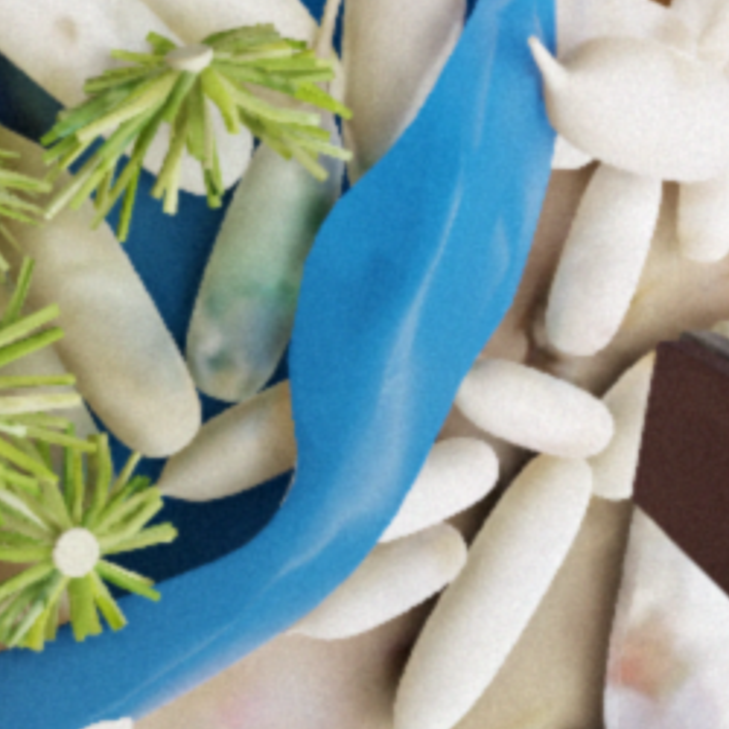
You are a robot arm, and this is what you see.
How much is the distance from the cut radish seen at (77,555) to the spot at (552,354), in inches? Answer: 16 inches
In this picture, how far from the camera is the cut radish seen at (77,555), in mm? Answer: 383 millimetres
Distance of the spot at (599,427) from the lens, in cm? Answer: 62 centimetres
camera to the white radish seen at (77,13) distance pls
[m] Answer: 0.41 metres
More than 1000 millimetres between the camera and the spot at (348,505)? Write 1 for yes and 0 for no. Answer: 0
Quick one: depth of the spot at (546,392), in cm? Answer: 59 centimetres
